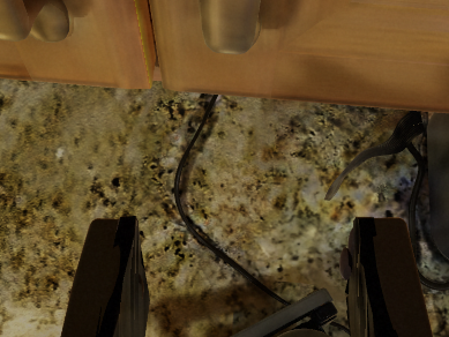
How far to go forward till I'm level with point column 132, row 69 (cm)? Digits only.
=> 11.0
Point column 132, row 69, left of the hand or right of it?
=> left
